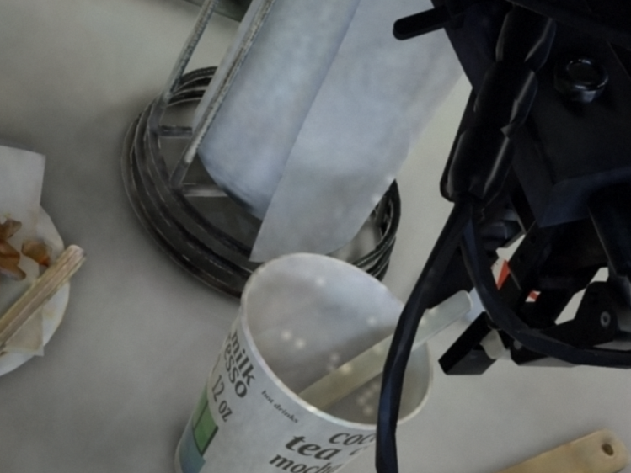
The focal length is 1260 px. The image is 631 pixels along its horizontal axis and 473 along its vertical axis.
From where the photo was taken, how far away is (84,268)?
63.8cm

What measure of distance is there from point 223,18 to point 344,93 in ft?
0.892

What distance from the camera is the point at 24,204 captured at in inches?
24.40

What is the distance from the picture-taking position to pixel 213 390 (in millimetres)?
537

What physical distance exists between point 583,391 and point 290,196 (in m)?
0.239

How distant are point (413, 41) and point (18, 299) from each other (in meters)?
0.217

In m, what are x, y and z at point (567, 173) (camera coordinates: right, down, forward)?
(0.067, -0.017, 0.335)

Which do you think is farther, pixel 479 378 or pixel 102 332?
pixel 479 378

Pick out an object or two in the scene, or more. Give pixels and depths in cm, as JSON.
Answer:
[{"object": "black wire holder", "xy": [154, 114], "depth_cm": 66.7}]

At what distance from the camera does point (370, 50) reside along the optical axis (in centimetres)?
56.5

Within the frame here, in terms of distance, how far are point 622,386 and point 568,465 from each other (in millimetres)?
96

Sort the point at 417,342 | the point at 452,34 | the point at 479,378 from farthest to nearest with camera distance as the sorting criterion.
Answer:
the point at 479,378, the point at 417,342, the point at 452,34

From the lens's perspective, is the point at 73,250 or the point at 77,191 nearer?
the point at 73,250

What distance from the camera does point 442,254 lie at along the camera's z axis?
0.303 m

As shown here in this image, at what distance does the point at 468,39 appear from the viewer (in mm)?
374

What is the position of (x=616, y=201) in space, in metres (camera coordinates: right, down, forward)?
(0.081, -0.009, 0.339)

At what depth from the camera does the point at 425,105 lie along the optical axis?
0.607 metres

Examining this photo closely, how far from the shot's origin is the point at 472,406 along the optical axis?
27.37 inches
